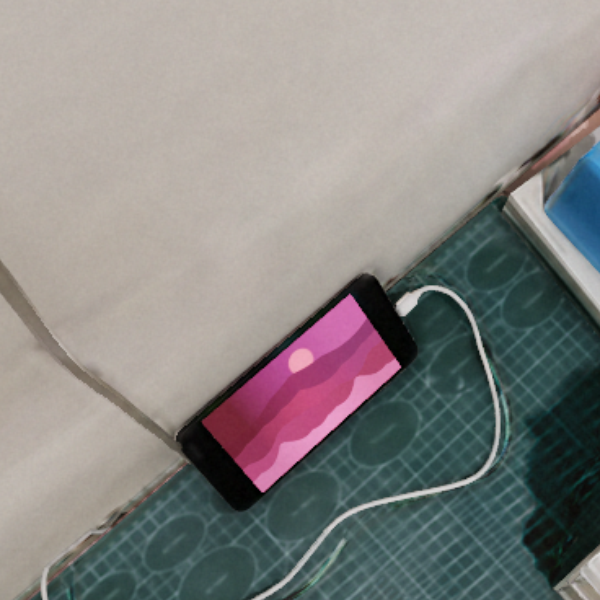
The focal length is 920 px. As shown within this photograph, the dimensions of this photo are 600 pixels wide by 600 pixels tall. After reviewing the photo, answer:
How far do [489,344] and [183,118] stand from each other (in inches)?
15.35

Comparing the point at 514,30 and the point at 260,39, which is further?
the point at 514,30

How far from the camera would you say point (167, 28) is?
10.50 inches

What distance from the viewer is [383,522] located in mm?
605

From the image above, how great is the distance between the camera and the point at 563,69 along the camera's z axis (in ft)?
1.914

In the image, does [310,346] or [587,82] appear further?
[587,82]

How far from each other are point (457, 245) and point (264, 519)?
0.241 metres

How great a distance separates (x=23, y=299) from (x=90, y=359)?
107mm

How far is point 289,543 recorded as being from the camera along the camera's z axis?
602 millimetres

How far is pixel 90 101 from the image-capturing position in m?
0.267

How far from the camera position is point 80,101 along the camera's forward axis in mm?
264

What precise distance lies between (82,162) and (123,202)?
0.036 metres

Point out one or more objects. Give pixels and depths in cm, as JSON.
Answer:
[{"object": "white charging cable", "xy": [411, 302], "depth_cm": 61.8}]

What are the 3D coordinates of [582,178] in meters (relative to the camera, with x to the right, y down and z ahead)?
(0.183, -0.078, 0.592)

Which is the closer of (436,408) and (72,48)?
(72,48)

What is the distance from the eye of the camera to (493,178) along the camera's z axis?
2.200ft

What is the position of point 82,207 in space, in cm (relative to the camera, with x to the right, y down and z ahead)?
(-6.8, -2.8, 30.5)

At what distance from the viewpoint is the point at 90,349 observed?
392mm
